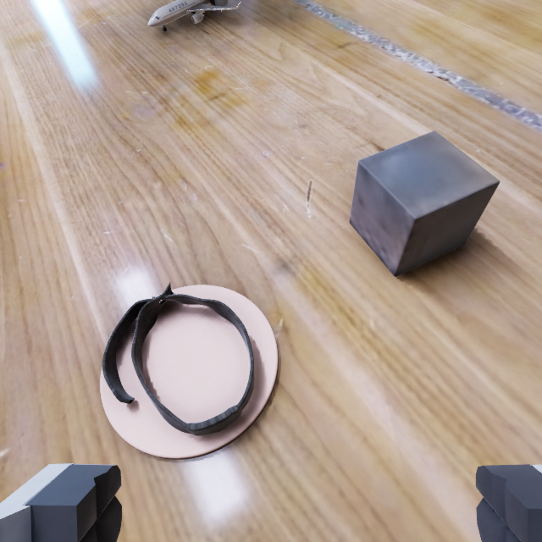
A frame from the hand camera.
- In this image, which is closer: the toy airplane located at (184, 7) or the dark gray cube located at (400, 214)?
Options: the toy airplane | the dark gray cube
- the dark gray cube
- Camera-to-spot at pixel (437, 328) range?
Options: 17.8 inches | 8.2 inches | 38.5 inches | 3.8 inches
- 8.2 inches
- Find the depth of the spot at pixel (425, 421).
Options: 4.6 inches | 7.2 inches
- 7.2 inches
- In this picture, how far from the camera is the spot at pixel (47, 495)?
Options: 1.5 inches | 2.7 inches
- 2.7 inches
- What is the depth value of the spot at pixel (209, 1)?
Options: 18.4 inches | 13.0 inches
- 18.4 inches
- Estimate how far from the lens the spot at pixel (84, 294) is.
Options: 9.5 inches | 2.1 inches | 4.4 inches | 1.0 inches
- 9.5 inches
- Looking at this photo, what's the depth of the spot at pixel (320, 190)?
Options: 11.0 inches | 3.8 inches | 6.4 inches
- 11.0 inches
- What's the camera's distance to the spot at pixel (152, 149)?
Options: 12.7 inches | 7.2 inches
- 12.7 inches
